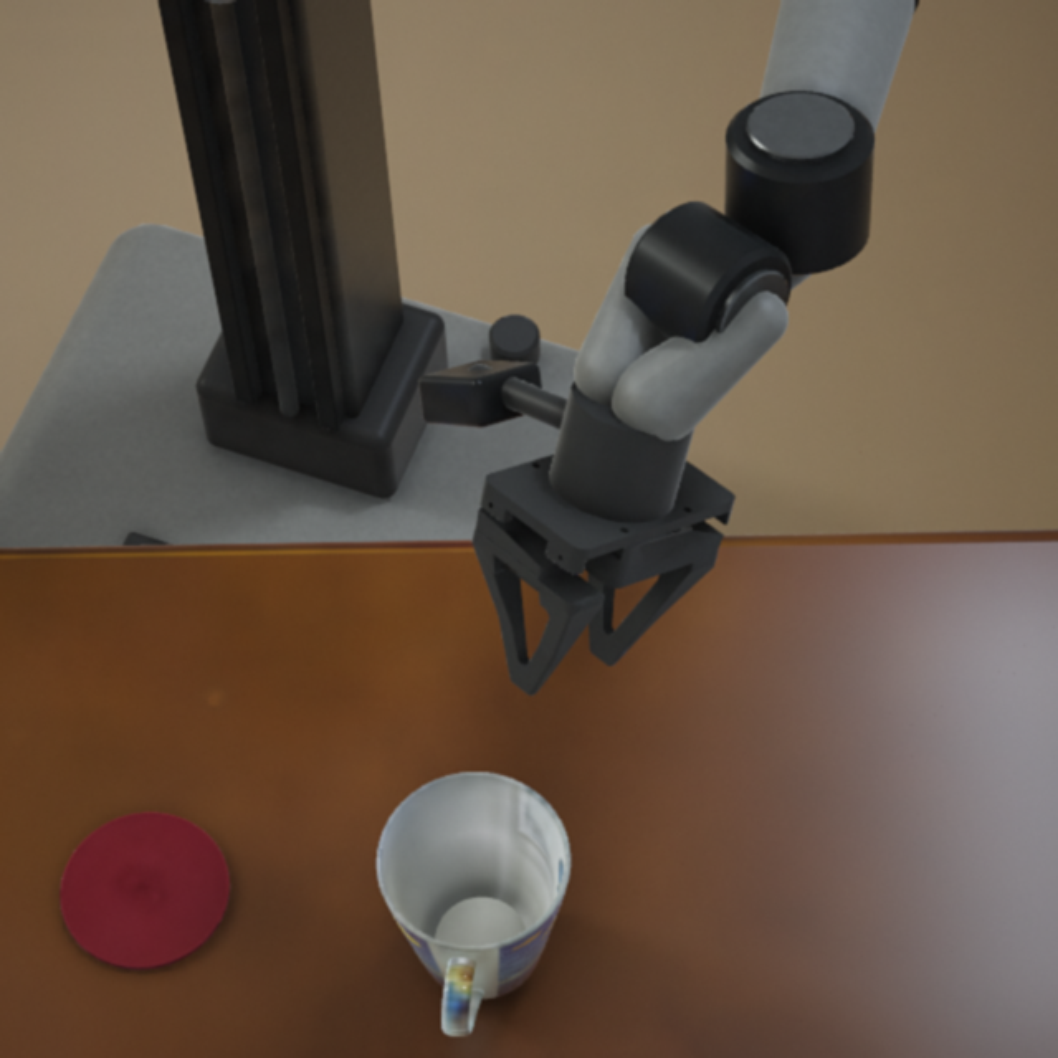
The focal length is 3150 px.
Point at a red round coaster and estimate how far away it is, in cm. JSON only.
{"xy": [138, 918], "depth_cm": 161.3}
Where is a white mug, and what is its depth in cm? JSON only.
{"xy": [473, 936], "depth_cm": 160.2}
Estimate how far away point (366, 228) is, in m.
2.214
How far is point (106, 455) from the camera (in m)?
2.436
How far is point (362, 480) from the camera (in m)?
2.391
